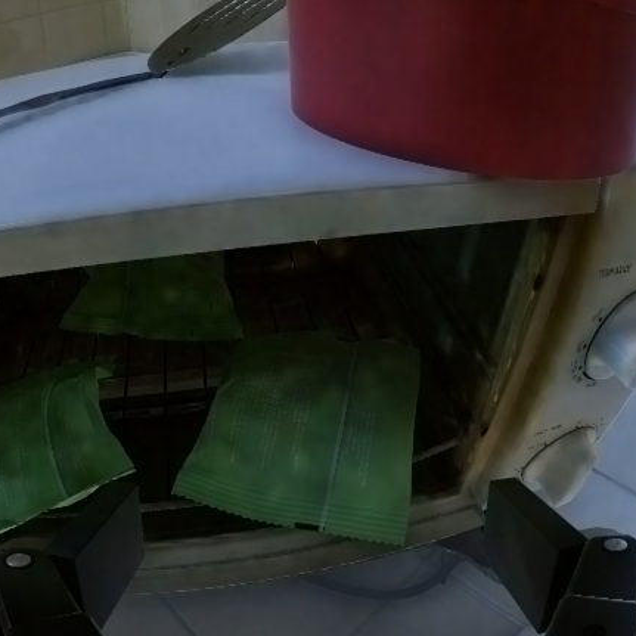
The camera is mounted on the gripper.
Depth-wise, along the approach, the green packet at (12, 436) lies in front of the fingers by 0.053 m.
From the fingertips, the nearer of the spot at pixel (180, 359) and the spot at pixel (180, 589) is the spot at pixel (180, 589).
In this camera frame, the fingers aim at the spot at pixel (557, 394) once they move up.
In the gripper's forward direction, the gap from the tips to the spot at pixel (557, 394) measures 0.036 m.
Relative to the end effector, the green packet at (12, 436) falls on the left.
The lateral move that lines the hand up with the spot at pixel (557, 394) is 0.090 m right.
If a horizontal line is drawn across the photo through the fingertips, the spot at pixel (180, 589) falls below it.
